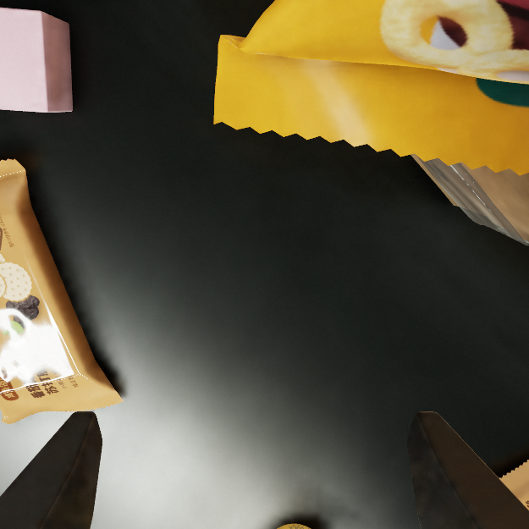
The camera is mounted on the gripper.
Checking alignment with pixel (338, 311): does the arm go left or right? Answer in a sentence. From the hand's current position, pixel (338, 311) is to the right.
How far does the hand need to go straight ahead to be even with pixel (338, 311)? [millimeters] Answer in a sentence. Counting only the direction the gripper points, pixel (338, 311) is ahead of the jaw tips by 145 millimeters.
